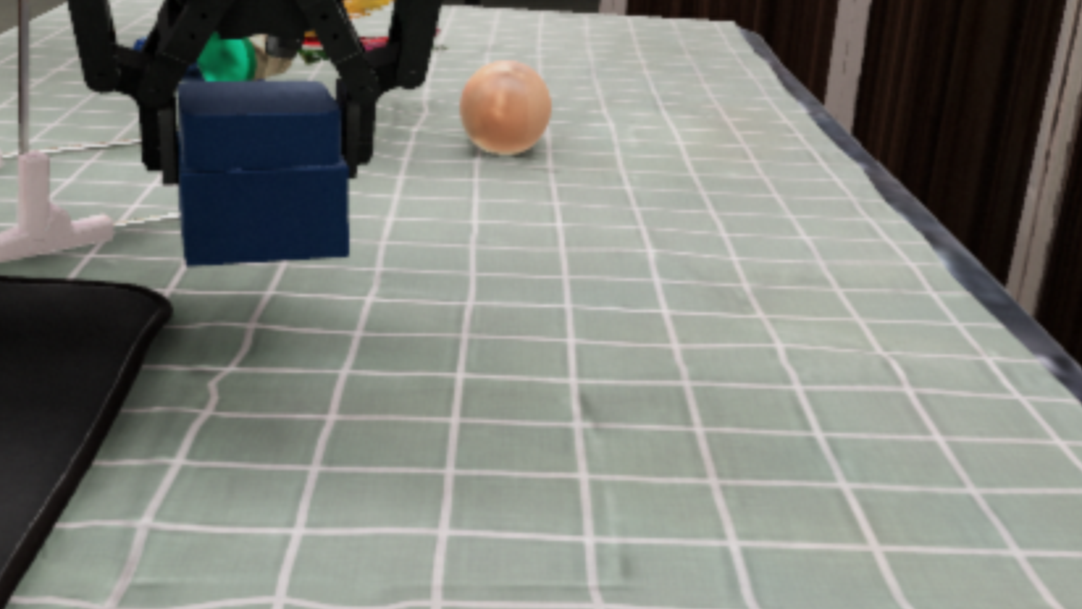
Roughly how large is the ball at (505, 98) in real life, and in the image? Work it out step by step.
Actual span ≈ 6.1 cm
Edges: (505, 60), (505, 154)
Span in the image = 154 - 60 = 94 px
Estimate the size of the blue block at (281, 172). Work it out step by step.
Actual span ≈ 6.4 cm
Edges: (178, 174), (348, 171)
Span in the image = √((348 - 178)² + (174 - 171)²) = 170 px
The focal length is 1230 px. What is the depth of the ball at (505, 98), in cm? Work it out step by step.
Depth = focal length × actual span / span in the image = 1230 × 6.1 / 94 = 79.8 cm
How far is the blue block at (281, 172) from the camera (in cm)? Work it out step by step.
Depth = focal length × actual span / span in the image = 1230 × 6.4 / 170 = 46.3 cm
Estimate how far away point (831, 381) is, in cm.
53.1
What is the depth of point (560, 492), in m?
0.434
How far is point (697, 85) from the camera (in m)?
1.072
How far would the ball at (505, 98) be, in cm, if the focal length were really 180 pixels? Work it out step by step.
Depth = focal length × actual span / span in the image = 180 × 6.1 / 94 = 11.7 cm
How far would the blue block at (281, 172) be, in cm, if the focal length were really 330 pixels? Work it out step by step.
Depth = focal length × actual span / span in the image = 330 × 6.4 / 170 = 12.4 cm
